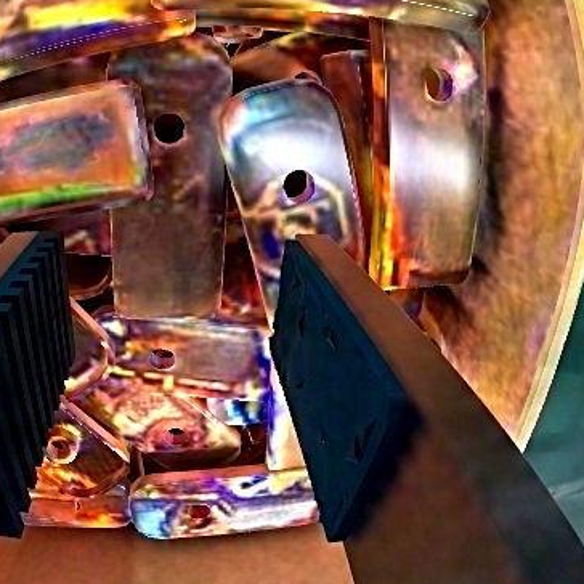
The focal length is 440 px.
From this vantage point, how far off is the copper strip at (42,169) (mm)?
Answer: The camera is 73 millimeters from the copper strip at (42,169).
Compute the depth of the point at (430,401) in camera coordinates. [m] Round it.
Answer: The camera is 0.04 meters from the point at (430,401).
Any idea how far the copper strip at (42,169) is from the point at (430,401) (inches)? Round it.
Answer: Straight line: 3 inches.
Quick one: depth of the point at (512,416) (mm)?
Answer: The point at (512,416) sits about 87 millimeters away.
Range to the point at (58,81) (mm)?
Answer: Roughly 75 millimeters.
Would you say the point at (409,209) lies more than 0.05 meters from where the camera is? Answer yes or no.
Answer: Yes.
